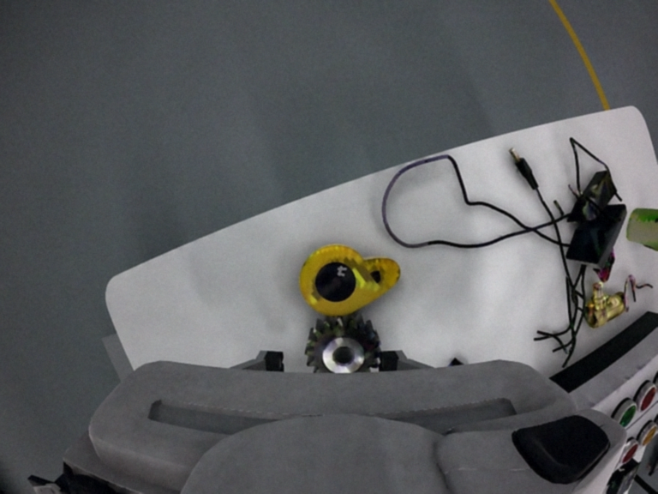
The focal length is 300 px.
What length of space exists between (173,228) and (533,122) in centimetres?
143.7

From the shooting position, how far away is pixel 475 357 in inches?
8.22

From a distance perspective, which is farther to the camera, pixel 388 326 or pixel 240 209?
pixel 240 209

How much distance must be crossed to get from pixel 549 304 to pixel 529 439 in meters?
0.205

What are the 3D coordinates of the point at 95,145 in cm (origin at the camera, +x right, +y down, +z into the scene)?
(-101.2, -44.0, 97.8)

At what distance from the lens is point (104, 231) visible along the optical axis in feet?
3.290

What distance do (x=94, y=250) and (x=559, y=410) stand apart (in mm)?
1428

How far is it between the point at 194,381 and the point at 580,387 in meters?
0.284

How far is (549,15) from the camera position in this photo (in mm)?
873

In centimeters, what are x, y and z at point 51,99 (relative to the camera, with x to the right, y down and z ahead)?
(-146.3, -78.0, 96.6)

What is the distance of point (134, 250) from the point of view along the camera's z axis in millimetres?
1004

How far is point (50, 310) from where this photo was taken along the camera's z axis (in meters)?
1.043

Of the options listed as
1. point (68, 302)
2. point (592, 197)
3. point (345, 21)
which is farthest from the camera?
point (68, 302)

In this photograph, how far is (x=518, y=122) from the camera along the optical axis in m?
0.930

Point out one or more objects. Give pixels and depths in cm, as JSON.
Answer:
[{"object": "small yellow tape measure", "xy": [342, 290], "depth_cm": 18.8}, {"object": "black power adapter", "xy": [600, 237], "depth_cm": 16.5}]

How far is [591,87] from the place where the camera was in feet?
2.939

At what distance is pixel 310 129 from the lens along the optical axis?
3.139ft

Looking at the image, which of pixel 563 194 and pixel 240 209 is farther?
pixel 240 209
